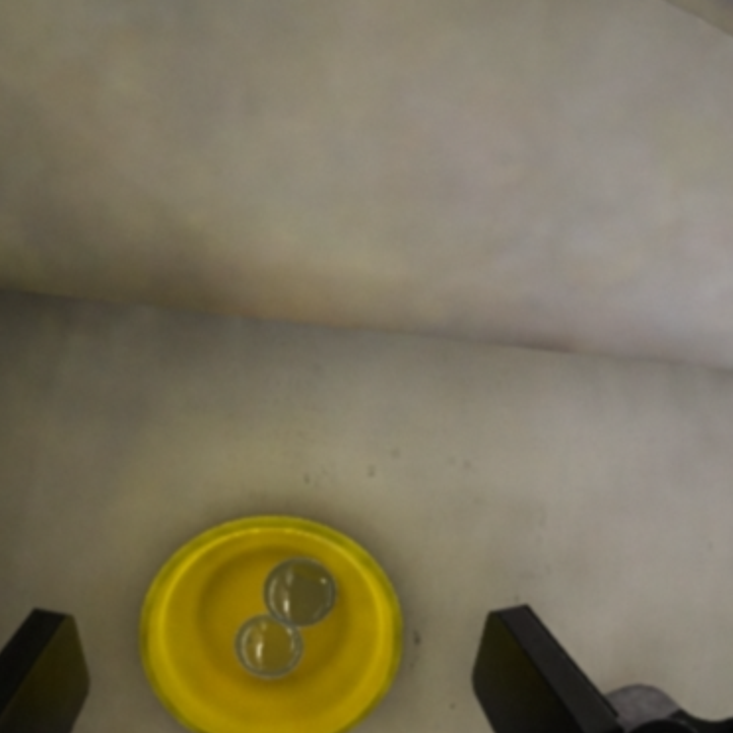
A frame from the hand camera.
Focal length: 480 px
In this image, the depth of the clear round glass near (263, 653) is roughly 11 cm.
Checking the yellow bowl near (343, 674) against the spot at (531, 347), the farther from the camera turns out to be the spot at (531, 347).
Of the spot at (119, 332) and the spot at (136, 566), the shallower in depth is the spot at (136, 566).
